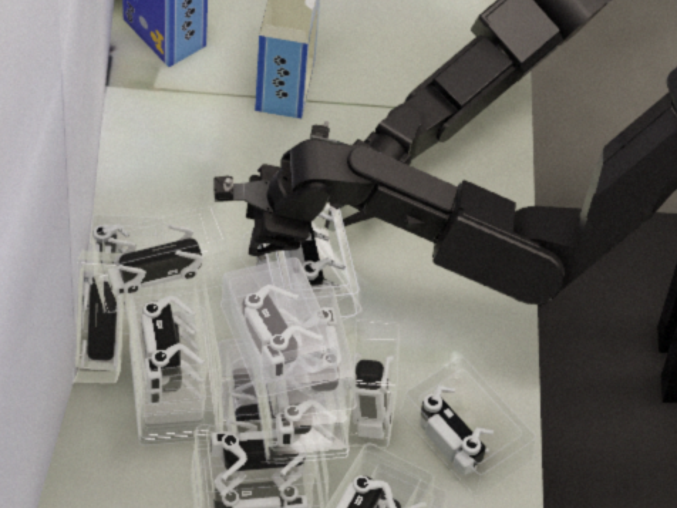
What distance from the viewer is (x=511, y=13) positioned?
3.49 meters

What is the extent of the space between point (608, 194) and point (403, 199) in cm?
26.2

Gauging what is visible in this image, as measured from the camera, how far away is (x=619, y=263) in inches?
160.72

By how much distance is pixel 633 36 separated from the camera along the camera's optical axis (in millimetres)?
4690

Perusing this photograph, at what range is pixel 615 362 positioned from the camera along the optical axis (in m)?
3.97

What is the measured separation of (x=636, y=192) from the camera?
311.0 centimetres

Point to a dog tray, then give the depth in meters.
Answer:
(460, 458), 3.233 meters

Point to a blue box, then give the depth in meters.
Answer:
(155, 10), 3.565 meters

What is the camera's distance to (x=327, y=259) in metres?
3.31

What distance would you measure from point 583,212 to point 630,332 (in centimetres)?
84.5

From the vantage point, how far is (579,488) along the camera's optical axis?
3.84 meters

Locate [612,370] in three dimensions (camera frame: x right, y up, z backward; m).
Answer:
(0.440, -0.187, -3.963)

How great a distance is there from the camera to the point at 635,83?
4625 millimetres

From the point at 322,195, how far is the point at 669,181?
44.2 centimetres

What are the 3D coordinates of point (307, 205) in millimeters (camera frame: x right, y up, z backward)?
(-40, 63, -3178)
